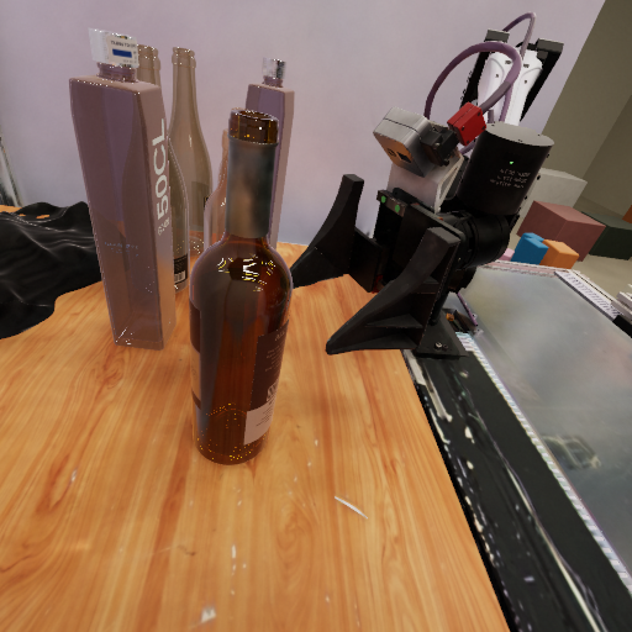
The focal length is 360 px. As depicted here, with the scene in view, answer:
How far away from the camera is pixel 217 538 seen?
29.2 centimetres

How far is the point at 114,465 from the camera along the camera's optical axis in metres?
0.324

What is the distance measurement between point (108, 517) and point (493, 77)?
0.604 metres

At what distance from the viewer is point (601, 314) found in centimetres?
75.3

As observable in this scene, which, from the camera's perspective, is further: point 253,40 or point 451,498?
point 253,40

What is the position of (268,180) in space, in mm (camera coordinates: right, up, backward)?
(-29, 81, -218)

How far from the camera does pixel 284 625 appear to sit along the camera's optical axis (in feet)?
0.839

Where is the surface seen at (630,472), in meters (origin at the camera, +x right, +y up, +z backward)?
(0.367, -0.182, -0.424)

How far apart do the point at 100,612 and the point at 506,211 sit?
1.409 feet

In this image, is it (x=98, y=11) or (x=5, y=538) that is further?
(x=98, y=11)

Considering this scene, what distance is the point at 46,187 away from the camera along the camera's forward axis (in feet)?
2.402

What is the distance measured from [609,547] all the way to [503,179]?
0.356 metres

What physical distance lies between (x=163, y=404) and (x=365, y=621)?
266 millimetres

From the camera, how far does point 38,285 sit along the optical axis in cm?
49.8

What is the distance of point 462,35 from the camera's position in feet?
2.081

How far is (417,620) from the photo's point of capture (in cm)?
27.2
